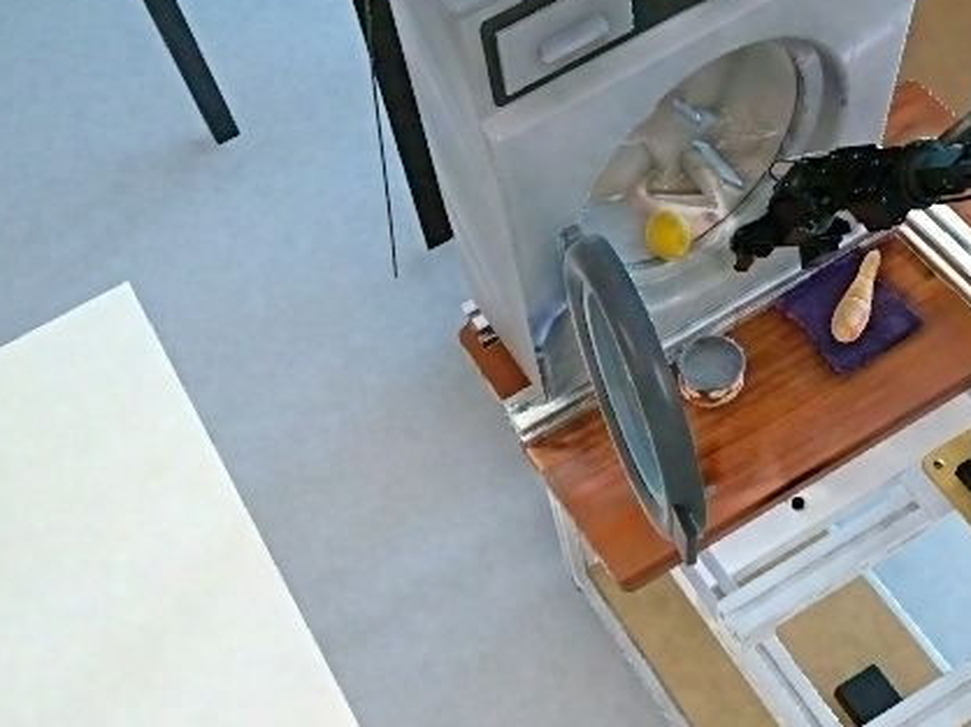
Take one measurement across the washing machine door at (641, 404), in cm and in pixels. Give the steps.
Actual span ≈ 24.3 cm
Edges: (579, 237), (696, 552)
Span in the image = √((696 − 579)² + (552 − 237)²) = 336 px
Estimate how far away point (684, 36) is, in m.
0.782
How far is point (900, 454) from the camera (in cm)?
106.8
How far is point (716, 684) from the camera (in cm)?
158.9
